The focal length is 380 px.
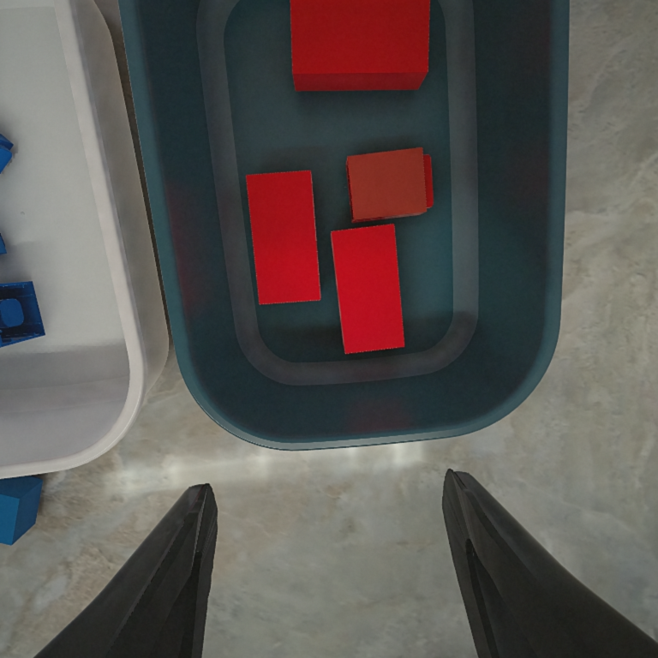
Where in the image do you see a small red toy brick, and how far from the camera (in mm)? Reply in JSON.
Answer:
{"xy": [401, 184], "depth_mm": 199}

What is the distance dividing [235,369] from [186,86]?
0.137 meters

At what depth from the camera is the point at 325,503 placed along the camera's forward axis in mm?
252

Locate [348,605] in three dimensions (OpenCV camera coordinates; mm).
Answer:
(13, 191, 266)

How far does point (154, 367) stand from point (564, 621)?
187mm

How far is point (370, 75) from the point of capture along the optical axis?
185 mm

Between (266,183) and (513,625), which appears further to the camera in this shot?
(266,183)

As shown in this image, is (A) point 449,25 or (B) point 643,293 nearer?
(A) point 449,25

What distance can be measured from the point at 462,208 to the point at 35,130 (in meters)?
0.235

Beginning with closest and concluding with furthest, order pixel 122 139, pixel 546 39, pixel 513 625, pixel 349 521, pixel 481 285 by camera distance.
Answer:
pixel 513 625 < pixel 546 39 < pixel 122 139 < pixel 481 285 < pixel 349 521

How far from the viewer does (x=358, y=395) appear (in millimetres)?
210

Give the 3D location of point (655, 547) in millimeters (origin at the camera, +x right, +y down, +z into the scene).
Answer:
(222, 148, 261)

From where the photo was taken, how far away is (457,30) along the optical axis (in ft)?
0.654

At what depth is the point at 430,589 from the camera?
0.265 m

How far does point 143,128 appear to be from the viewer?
147 mm

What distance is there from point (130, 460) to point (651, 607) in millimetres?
370

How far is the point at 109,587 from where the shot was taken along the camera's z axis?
62mm

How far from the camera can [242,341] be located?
8.79 inches
